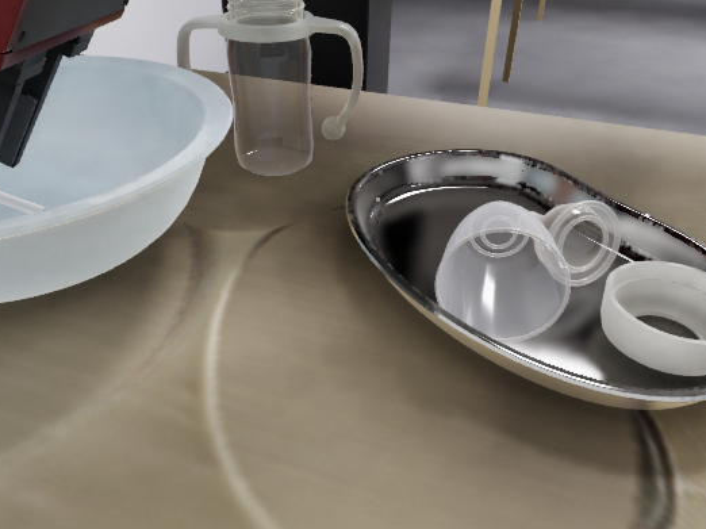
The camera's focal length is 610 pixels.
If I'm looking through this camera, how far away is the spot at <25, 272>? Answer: About 214 mm
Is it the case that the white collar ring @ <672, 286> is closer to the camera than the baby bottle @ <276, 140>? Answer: Yes
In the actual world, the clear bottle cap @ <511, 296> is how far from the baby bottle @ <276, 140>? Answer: About 162 mm
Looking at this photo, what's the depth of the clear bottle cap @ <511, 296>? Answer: About 259 mm
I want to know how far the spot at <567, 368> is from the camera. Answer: About 226 mm
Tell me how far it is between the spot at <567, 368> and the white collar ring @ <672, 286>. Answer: About 64 mm
